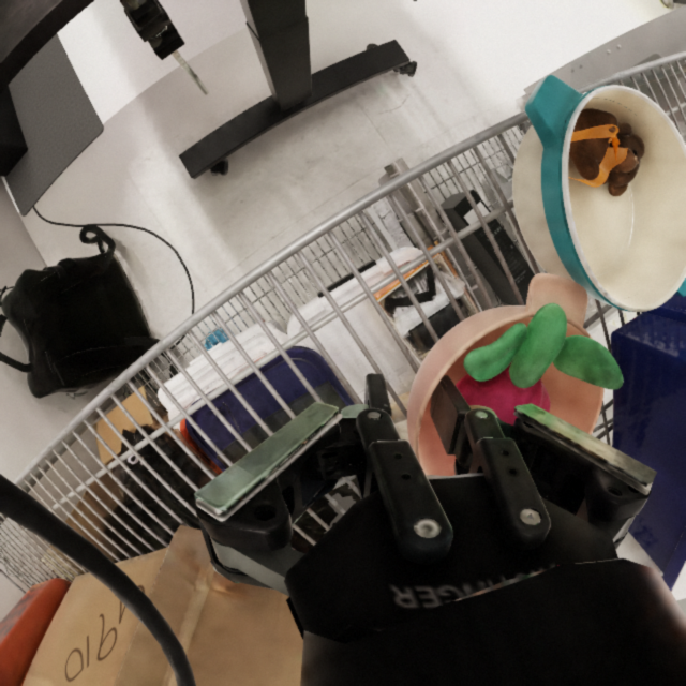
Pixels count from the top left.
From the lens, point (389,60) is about 66.4 centimetres away.
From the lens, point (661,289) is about 15.0 centimetres away.
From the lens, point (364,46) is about 72.3 centimetres away.
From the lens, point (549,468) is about 11.1 centimetres away.
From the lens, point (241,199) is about 83.9 centimetres away.
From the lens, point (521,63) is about 74.1 centimetres away.
